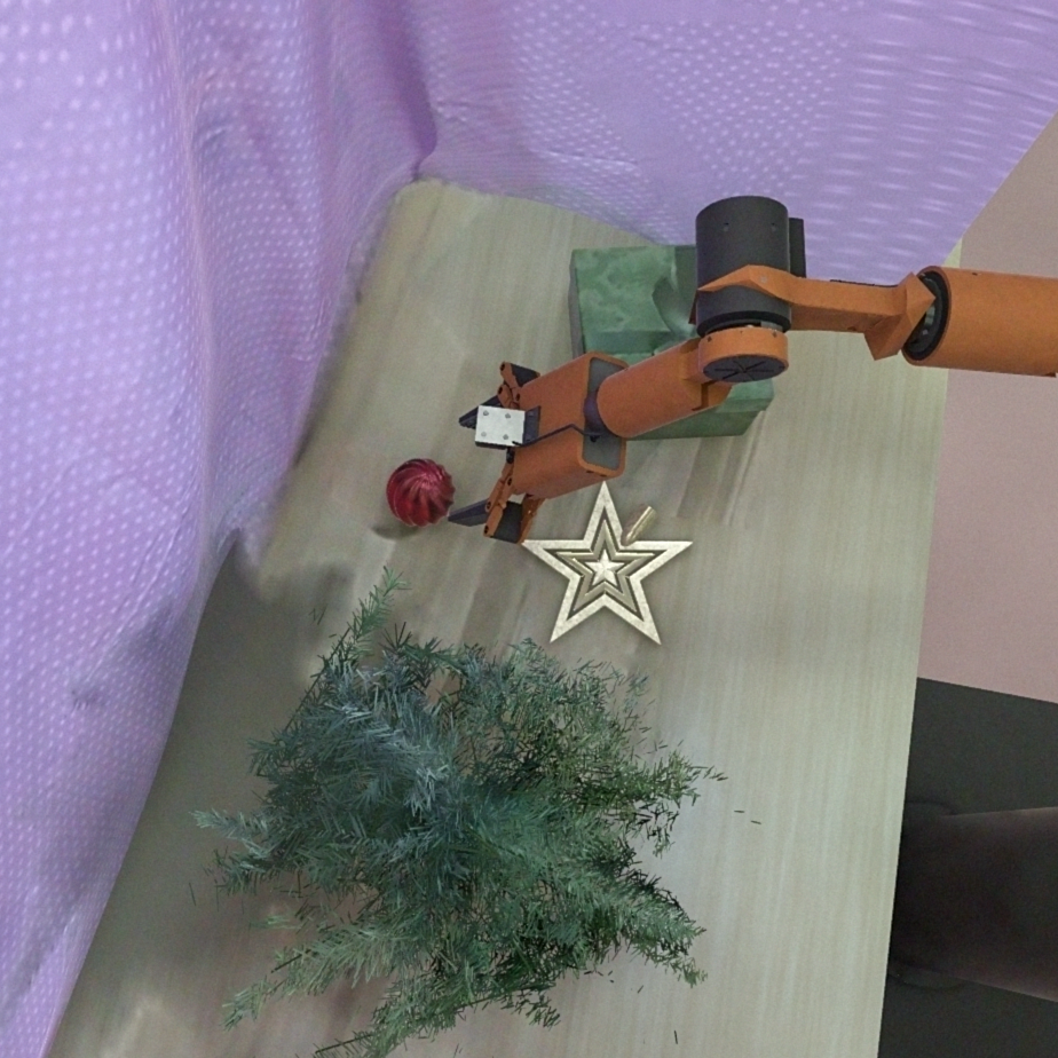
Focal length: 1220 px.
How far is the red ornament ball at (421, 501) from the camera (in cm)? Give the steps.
True size ≈ 6.0 cm
Opposite edges: (421, 458), (421, 527)
Size in the image = 527 − 458 = 69 px
Depth = focal length × true size ÷ size in the image = 1220 × 6.0 ÷ 69 = 106.1 cm
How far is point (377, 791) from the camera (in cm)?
73.0
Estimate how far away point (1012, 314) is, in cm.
71.1
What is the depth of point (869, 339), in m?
0.75
